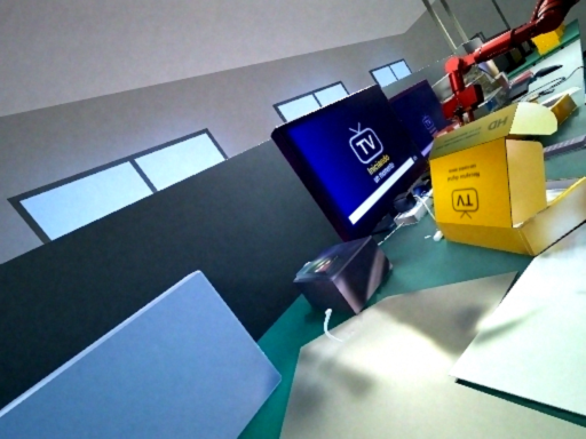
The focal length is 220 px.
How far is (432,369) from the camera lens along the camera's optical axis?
34.2cm

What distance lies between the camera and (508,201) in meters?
0.408

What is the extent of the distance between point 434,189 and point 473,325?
0.350 meters

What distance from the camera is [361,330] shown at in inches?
20.04

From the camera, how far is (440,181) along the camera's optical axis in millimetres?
567

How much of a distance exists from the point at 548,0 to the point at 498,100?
2.718 ft

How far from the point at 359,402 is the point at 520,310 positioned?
286mm

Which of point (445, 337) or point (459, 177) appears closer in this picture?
point (445, 337)

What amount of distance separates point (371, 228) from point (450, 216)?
0.295 metres

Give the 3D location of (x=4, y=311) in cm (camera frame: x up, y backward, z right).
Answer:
(-22.0, -53.3, -68.9)

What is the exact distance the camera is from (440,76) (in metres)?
2.228

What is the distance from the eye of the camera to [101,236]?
0.655 metres

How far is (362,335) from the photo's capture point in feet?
1.622

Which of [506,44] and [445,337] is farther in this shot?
[506,44]

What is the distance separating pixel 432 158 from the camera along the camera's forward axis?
0.586 metres

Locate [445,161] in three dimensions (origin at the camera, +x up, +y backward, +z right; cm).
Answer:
(13.9, -54.0, 36.9)

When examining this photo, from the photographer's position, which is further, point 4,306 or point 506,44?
point 506,44

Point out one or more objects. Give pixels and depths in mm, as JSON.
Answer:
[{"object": "open yellow box", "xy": [504, 172], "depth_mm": 409}, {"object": "monitor", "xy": [359, 182], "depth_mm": 856}, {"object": "dark purple box", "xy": [340, 286], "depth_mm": 558}]
